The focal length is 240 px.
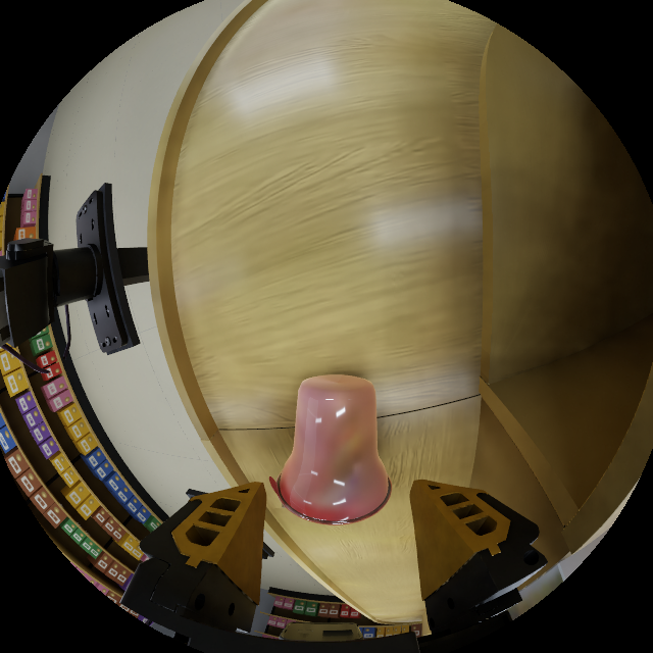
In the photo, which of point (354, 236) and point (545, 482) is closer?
point (545, 482)

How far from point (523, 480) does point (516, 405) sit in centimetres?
4.9

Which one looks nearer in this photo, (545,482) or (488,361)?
(545,482)

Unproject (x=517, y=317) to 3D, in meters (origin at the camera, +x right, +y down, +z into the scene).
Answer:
(0.134, -0.006, 0.131)

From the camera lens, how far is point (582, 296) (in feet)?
0.376

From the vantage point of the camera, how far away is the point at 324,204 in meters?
0.147

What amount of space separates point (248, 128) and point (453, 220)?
17.0cm

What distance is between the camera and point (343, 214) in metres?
0.148

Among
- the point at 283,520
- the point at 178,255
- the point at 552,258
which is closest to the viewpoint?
the point at 552,258

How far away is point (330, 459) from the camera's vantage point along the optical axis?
12.7 cm

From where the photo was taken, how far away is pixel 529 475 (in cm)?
8.4

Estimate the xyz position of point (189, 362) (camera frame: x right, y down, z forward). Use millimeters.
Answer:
(-127, 34, 196)

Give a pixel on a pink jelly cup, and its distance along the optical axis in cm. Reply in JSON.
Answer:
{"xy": [343, 419], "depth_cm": 12.9}

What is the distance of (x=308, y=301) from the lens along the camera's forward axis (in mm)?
167

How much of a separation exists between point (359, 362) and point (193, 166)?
0.214 metres

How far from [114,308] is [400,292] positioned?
0.946ft

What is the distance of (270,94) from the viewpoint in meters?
0.125

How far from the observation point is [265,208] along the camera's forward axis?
6.04 inches
